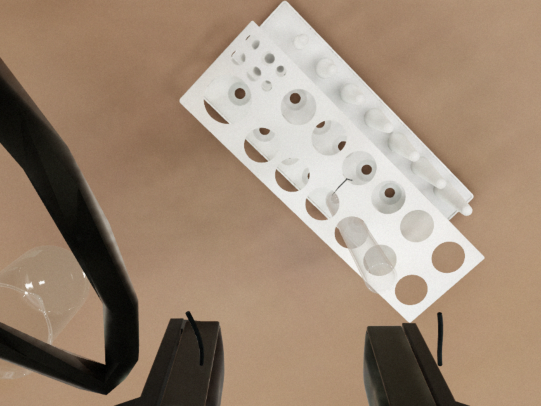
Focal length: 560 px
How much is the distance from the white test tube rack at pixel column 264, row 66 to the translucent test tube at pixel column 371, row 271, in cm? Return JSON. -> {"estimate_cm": 14.7}
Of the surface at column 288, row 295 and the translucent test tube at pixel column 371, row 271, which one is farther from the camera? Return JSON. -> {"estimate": "surface at column 288, row 295"}
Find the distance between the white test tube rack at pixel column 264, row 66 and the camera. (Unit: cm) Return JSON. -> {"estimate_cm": 36.1}
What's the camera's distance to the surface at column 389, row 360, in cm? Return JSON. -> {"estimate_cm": 15.6}
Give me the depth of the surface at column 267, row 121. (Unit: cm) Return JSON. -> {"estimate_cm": 36.9}
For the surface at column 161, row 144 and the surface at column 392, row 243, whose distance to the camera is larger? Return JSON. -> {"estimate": "surface at column 161, row 144"}
